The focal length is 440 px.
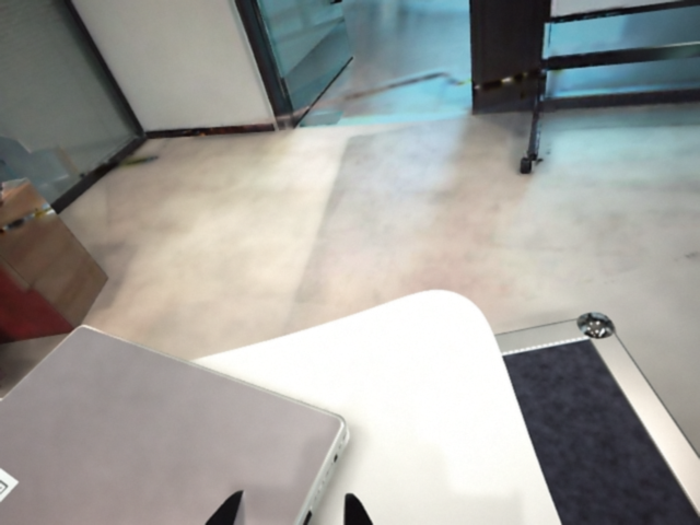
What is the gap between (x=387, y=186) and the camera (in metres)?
1.820

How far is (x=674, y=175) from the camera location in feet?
4.897

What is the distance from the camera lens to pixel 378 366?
0.372 meters

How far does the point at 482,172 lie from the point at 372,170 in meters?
0.477

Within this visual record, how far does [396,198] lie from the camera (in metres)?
1.744

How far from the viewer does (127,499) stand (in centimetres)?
31.0

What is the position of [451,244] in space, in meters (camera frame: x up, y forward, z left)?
(0.061, 1.479, -0.343)

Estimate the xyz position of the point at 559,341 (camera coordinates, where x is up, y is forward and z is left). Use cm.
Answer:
(-9.2, 50.9, -24.4)

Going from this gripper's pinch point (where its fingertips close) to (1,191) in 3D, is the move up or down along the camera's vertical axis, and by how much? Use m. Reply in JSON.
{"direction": "up", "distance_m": 0.283}

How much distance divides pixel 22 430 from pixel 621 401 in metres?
0.564

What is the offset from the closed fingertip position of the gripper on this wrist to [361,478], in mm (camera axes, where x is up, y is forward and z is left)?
(-97, 213, -20)

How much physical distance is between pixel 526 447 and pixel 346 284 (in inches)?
45.48

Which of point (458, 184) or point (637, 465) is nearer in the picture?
point (637, 465)

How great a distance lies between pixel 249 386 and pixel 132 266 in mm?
1650

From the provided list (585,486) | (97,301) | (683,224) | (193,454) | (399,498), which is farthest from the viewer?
(97,301)

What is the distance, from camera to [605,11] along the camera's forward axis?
1.448 m

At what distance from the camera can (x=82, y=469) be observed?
13.18 inches

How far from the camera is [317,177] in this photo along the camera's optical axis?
1996mm

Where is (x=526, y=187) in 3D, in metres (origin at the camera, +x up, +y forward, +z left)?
(0.278, 1.617, -0.655)

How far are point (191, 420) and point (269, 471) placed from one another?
85mm

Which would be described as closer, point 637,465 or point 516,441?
point 516,441

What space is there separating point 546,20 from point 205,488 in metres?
1.748

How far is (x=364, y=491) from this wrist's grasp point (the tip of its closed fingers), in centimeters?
23.2

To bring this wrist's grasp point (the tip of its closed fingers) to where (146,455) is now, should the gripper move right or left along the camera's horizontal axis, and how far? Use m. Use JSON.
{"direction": "left", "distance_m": 0.143}

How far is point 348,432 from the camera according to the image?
1.059 feet

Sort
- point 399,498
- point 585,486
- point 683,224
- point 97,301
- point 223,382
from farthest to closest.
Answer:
point 97,301 → point 683,224 → point 585,486 → point 223,382 → point 399,498

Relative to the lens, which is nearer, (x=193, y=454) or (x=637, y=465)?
(x=193, y=454)
